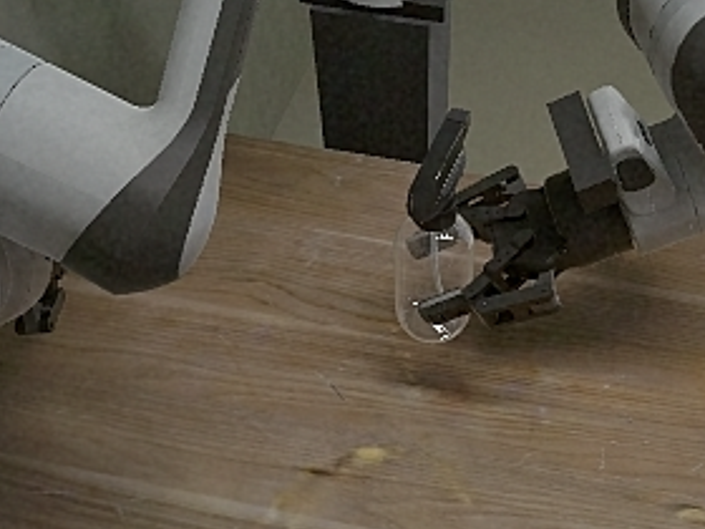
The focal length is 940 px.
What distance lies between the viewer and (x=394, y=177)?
0.922 metres

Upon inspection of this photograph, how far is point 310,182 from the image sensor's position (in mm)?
923

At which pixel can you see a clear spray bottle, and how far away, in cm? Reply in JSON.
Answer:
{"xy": [434, 270], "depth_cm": 69.1}

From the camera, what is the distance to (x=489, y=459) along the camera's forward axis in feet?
2.326

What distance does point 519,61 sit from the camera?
245.5cm

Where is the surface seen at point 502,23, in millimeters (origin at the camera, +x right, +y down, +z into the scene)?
(409, -642, 2565)

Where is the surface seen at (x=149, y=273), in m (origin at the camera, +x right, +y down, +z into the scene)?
(-0.108, 0.006, 0.522)

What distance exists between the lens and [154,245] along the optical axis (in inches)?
20.07

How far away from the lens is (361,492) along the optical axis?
0.698m

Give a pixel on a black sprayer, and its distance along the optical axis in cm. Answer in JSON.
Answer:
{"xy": [439, 192], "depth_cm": 64.9}

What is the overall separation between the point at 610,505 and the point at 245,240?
404 mm

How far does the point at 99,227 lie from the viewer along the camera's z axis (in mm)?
504

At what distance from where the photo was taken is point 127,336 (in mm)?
809
